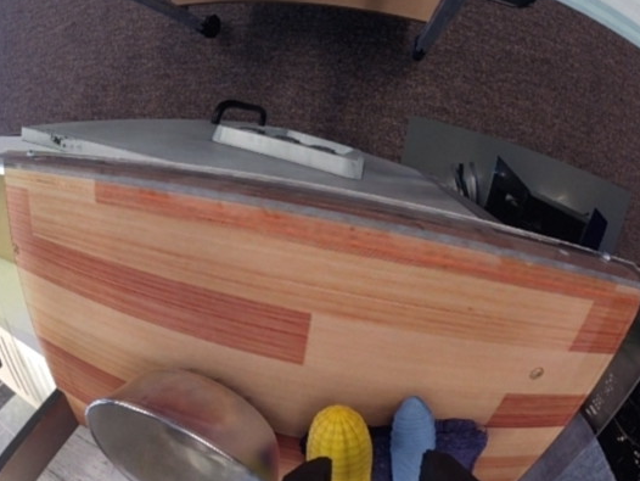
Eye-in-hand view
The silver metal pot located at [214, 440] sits 11 centimeters from the camera.
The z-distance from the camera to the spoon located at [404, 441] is 13 centimeters.
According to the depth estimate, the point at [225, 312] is 14 centimeters from the camera.
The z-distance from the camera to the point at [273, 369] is 15 centimeters.
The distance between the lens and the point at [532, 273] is 11 centimeters.
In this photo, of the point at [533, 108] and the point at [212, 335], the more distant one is the point at [533, 108].
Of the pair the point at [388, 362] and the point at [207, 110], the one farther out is the point at [207, 110].
